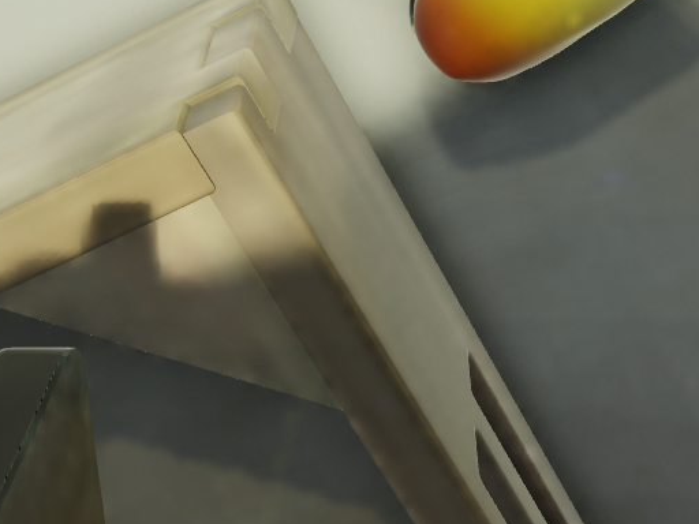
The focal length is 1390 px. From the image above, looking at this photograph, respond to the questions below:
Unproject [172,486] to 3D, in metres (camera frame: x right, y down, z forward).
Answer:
(-0.030, 0.039, 0.241)

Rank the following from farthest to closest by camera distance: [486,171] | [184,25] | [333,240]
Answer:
[486,171] → [184,25] → [333,240]

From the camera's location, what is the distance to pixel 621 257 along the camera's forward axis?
22.4cm

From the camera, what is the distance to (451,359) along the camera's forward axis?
203mm

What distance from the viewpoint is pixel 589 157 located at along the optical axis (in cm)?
21.5

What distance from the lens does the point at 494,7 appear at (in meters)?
0.18

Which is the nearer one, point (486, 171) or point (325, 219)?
point (325, 219)

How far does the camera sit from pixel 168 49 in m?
0.19

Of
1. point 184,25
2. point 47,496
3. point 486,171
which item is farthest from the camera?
point 486,171

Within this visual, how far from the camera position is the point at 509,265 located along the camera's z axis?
225mm

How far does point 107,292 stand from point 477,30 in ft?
0.19

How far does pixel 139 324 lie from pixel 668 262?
0.10 metres

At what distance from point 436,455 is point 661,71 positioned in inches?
2.82

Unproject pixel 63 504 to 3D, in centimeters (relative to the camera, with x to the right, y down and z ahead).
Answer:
(-2.1, 1.8, 10.5)

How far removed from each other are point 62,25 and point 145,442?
0.07 metres

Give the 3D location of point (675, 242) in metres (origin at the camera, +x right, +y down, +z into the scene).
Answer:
(0.053, -0.003, 0.222)

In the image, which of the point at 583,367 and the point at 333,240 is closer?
the point at 333,240

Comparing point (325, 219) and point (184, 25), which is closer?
point (325, 219)

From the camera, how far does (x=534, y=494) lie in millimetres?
231

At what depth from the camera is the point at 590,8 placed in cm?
17.4

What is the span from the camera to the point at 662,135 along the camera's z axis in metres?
0.21

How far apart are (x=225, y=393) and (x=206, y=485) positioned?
19 millimetres

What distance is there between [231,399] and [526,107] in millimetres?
69
